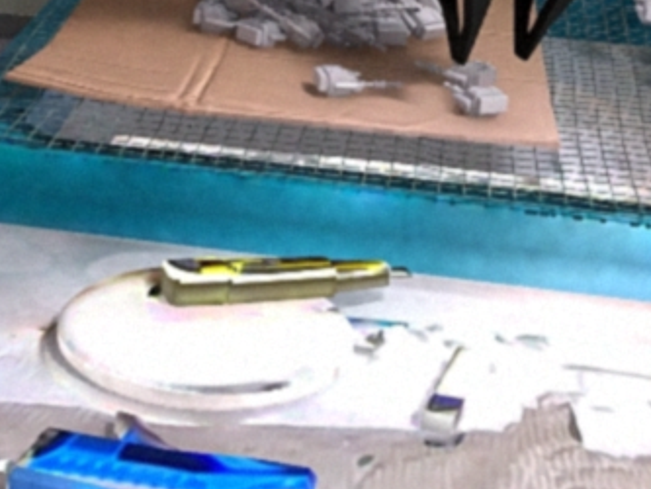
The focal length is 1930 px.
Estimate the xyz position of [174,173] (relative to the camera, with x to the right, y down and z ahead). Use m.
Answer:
(-0.100, -0.047, 1.276)

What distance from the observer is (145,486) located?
3.130 feet

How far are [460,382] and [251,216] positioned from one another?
234mm

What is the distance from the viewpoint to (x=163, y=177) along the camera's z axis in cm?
127.9

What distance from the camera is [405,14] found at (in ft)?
5.157

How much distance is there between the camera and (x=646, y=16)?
167.6 centimetres

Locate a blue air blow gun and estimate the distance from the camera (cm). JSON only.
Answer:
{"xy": [212, 486], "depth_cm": 96.0}

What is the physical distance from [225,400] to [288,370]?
4.6cm

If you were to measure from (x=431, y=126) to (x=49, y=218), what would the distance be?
28.0cm

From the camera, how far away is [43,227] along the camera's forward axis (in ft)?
4.280

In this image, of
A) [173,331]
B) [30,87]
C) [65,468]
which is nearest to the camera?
[65,468]

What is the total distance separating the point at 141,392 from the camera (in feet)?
3.532

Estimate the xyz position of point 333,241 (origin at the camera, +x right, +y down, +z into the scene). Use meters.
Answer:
(0.005, -0.002, 1.282)

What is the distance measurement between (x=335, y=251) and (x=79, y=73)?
25.7 centimetres

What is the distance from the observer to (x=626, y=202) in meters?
1.283

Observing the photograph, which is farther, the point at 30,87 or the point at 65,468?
the point at 30,87

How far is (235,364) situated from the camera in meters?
1.102

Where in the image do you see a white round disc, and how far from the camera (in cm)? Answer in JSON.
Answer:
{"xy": [137, 355], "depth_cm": 110.3}

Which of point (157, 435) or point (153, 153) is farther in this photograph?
point (153, 153)
